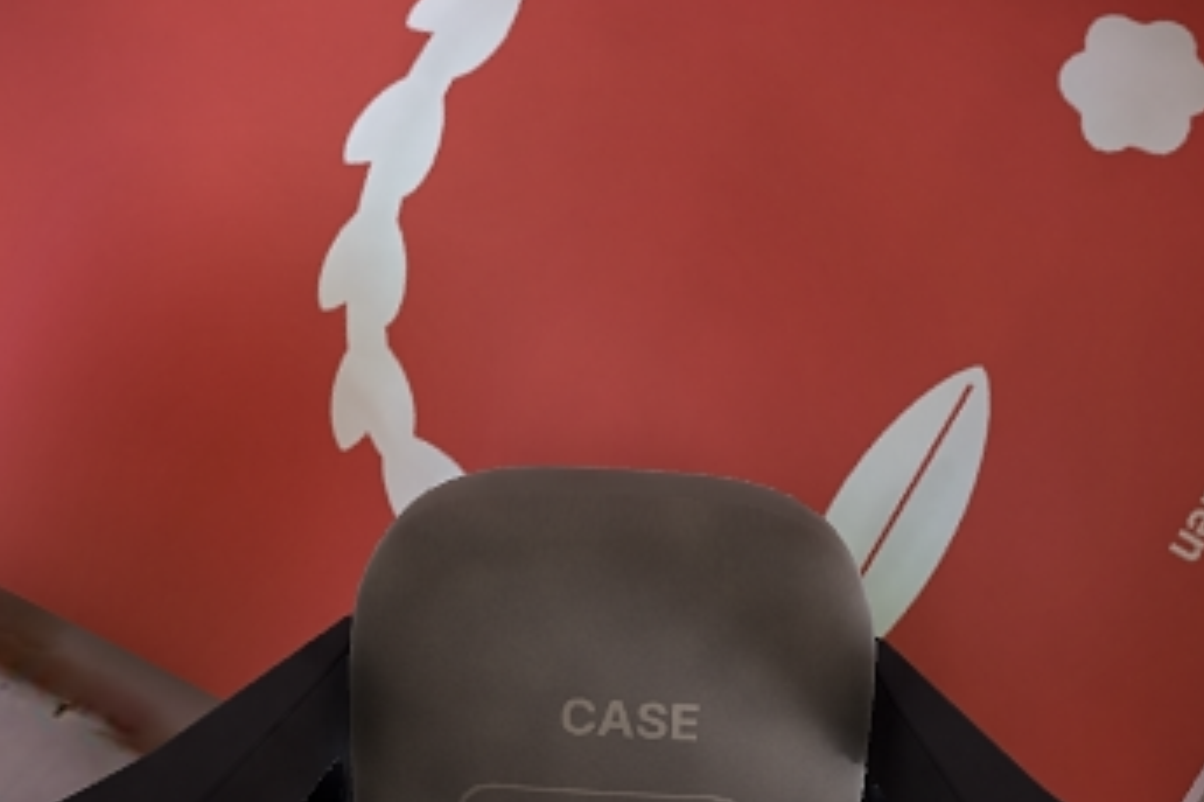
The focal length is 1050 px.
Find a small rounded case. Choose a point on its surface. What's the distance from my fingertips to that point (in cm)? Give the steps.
Where the fingertips would meet: at (614, 672), depth ≈ 11.2 cm
Small rounded case: at (607, 656), depth ≈ 9.0 cm
Forward = object depth − fingertip depth = 9.0 − 11.2 = -2.2 cm
Right of the fingertips ≈ 0.0 cm
Down from the fingertips ≈ -0.7 cm
Total distance = √(forward² + right² + down²) = √((-2.2)² + 0.0² + (-0.7)²) = 2.3 cm
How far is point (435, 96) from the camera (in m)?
0.183
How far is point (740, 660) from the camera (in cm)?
9.0
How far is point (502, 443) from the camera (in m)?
0.191
